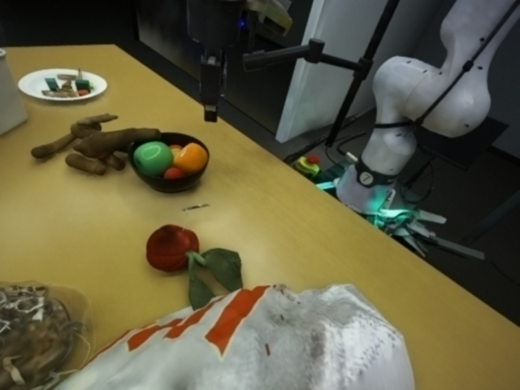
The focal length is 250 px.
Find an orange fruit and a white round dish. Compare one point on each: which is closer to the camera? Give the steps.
Orange fruit: pixel (193, 162), depth ≈ 52.2 cm
White round dish: pixel (36, 84), depth ≈ 76.4 cm
Compare the depths: 52.2 < 76.4
Closer: orange fruit
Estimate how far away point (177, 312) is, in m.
0.385
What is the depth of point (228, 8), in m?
0.324
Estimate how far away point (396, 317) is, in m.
0.454
